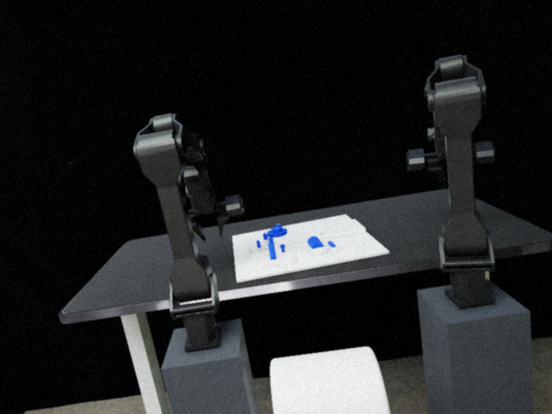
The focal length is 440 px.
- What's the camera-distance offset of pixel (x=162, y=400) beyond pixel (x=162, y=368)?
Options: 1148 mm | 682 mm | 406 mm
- 682 mm
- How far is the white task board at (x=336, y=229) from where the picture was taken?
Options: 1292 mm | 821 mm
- 1292 mm
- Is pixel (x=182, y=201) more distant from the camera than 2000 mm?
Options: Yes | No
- No
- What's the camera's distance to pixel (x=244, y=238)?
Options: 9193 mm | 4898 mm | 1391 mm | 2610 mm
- 1391 mm
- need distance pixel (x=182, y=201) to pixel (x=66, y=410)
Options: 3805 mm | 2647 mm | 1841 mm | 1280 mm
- 1841 mm
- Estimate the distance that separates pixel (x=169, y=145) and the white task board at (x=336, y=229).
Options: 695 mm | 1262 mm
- 695 mm
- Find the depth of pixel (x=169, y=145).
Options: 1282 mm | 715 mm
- 715 mm
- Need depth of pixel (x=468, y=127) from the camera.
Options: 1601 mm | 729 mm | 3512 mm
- 729 mm
